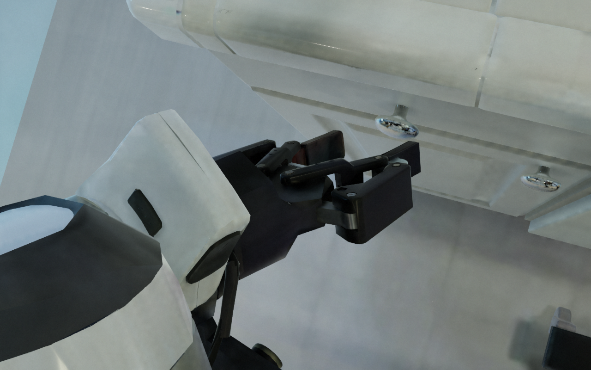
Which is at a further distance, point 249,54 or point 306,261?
point 306,261

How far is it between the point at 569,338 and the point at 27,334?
1.055 metres

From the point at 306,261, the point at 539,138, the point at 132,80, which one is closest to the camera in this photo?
the point at 539,138

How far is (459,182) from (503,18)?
515mm

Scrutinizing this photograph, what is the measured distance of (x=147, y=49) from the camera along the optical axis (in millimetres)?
1419

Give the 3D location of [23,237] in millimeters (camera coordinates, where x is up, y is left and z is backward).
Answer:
(-16, 83, -198)

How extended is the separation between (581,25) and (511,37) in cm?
3.6

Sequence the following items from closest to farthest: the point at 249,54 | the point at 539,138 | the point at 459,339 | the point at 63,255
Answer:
1. the point at 63,255
2. the point at 249,54
3. the point at 539,138
4. the point at 459,339

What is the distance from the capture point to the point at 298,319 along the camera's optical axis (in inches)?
50.36

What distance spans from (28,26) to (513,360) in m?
1.259

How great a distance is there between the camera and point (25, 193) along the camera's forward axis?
1.447 metres

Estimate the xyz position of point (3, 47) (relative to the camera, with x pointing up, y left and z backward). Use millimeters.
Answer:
(317, 676, -1502)

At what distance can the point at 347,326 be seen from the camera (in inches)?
49.44

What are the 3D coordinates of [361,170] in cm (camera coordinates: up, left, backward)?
(0.8, -3.9, -38.8)

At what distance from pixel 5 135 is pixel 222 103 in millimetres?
522

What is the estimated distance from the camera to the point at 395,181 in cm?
36.4

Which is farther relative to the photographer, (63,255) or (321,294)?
(321,294)

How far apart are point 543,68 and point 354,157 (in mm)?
598

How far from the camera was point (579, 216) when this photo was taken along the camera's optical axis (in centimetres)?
70.2

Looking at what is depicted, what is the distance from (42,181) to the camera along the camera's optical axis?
4.725 feet

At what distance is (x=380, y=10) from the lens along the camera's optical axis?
36.6 centimetres

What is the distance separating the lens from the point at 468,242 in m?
1.223

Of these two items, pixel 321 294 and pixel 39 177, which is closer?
pixel 321 294
